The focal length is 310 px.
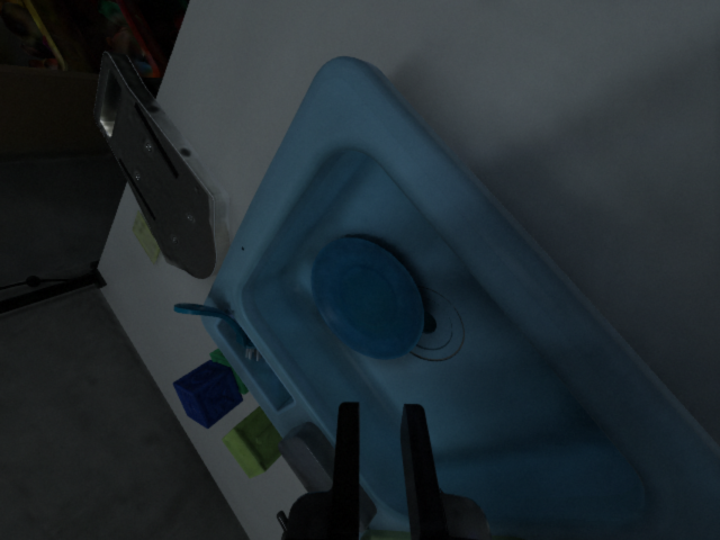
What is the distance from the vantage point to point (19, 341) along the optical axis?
0.698 meters

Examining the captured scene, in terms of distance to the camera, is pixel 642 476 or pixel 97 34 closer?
pixel 642 476

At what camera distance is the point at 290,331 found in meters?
0.262

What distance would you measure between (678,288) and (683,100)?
92 millimetres

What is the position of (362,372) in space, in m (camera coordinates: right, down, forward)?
(0.002, 0.089, 0.273)

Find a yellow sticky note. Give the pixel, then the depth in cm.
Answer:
[153,249], 52.8 cm

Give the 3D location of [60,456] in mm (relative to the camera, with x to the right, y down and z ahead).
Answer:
(-651, 405, 684)

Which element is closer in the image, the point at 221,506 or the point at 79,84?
the point at 79,84

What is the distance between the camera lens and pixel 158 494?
2.533 ft

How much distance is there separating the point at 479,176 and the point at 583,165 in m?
0.054

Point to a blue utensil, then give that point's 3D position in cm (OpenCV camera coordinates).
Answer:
[245, 344], at (-9.4, 6.2, 25.9)

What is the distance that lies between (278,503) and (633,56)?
2.641ft

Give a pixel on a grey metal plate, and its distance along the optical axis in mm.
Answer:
(197, 226), 384 mm

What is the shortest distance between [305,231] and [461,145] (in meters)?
0.117

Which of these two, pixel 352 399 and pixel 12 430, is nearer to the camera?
pixel 352 399

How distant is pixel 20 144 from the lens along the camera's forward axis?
2.451ft

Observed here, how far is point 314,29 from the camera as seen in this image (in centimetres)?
22.9

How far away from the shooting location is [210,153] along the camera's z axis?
0.351 metres

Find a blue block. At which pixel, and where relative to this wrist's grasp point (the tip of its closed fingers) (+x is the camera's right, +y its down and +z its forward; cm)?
(201, 384), offset (-20.1, 8.6, 26.9)

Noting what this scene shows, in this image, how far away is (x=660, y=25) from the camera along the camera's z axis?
13.7cm

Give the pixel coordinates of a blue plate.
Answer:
(390, 308)

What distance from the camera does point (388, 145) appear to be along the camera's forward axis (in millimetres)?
124
